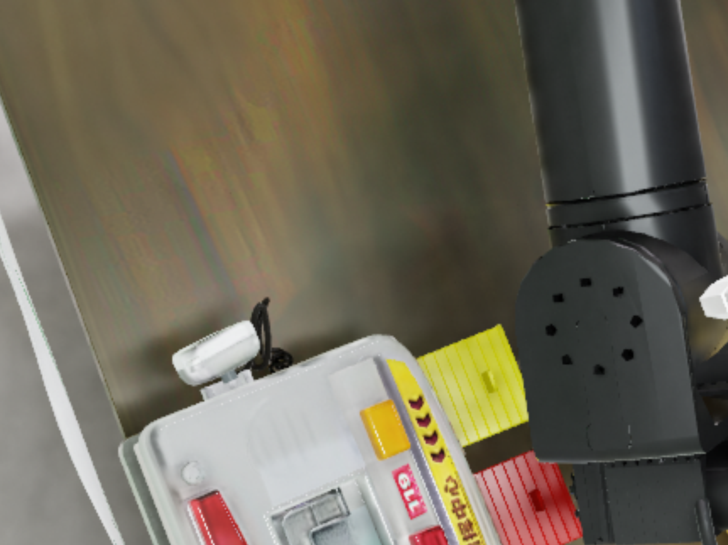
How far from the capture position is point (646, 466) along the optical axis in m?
0.87

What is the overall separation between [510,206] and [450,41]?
0.365 ft

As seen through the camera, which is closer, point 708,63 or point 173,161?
point 173,161

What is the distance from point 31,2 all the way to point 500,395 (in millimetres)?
370

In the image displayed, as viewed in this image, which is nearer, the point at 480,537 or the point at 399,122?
the point at 480,537

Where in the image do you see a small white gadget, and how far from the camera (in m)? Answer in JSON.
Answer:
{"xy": [228, 343], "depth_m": 0.990}

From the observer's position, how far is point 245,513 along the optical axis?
956 mm

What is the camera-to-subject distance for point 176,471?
951mm

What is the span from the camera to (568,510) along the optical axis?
3.439 feet

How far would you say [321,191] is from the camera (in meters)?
1.15

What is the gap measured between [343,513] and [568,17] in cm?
30.0

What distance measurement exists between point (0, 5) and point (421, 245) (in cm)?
29.6

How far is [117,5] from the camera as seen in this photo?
1138mm

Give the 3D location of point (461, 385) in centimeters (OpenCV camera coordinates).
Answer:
(5.4, 6.3, 104.6)

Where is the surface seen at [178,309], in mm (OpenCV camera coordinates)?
(-112, 22, 1123)

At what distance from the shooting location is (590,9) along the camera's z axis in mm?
841

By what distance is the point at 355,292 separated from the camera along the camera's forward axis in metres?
1.15

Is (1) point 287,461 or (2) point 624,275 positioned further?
(1) point 287,461
